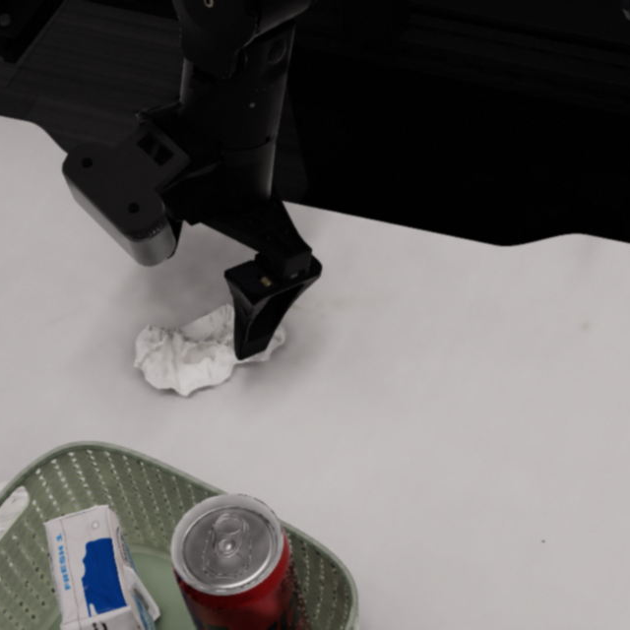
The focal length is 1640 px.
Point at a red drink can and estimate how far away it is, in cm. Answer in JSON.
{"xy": [260, 581], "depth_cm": 76.7}
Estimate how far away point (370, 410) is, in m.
1.000
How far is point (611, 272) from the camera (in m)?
1.041
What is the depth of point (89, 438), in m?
1.016
